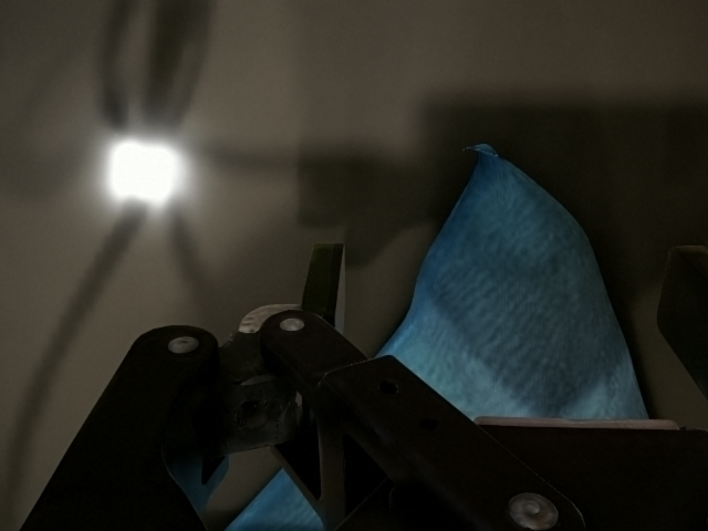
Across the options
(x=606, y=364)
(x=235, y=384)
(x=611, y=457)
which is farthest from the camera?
(x=606, y=364)

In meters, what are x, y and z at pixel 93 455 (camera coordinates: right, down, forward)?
(-0.034, 0.025, 0.090)

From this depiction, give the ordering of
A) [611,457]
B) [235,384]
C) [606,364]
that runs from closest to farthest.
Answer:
[611,457]
[235,384]
[606,364]

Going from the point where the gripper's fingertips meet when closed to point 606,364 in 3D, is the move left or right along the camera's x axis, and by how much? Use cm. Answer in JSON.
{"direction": "right", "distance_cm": 2.8}

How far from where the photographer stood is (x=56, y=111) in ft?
0.583

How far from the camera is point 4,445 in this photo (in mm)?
189

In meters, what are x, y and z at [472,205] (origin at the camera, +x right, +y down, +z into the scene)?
(0.027, -0.014, 0.154)

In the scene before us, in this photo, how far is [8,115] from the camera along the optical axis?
0.583 ft

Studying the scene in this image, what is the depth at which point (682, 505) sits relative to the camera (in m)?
0.085

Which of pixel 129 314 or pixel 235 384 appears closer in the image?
pixel 235 384

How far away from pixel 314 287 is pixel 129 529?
6.7cm

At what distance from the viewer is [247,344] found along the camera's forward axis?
4.96 inches

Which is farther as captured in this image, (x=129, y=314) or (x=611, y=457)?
(x=129, y=314)

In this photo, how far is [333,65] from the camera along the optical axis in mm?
177

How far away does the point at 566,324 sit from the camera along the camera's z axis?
0.540ft

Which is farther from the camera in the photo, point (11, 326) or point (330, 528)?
point (11, 326)

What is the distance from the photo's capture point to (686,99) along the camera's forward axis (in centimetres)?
18.0

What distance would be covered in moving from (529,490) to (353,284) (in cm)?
11.1

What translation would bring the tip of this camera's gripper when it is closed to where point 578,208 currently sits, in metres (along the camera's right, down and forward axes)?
(0.024, -0.015, 0.010)

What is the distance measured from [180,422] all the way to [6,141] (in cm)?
11.5

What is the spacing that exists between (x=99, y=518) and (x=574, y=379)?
0.407 feet

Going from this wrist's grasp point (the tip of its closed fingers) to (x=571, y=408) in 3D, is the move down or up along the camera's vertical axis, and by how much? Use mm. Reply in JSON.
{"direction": "down", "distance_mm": 37}

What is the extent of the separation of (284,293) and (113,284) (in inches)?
1.81

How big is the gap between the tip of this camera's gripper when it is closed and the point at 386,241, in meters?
0.029

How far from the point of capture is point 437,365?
0.174 meters

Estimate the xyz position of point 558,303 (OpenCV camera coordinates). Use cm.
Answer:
(4.8, 0.9, 16.2)

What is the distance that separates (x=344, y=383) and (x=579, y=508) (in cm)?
3.4
